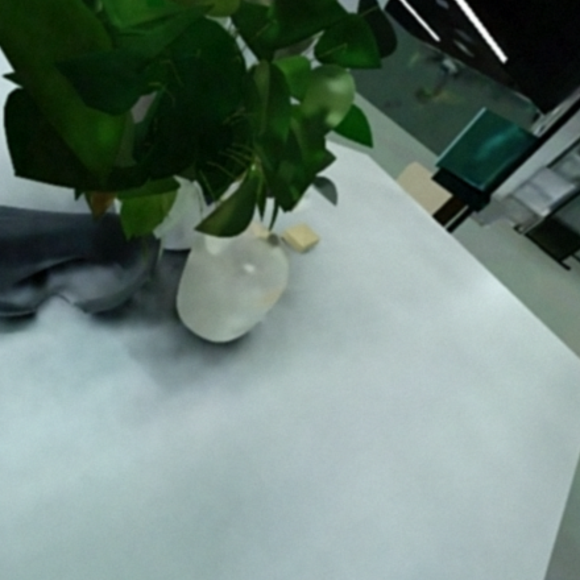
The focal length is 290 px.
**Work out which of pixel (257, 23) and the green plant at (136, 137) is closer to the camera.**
The green plant at (136, 137)

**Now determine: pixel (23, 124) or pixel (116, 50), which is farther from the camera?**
Pixel (23, 124)

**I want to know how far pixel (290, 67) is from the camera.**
About 21.1 centimetres

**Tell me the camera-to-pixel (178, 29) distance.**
About 13.5 centimetres

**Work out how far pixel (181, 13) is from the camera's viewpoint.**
About 14.5 centimetres

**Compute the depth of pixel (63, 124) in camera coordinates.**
About 10.2 centimetres

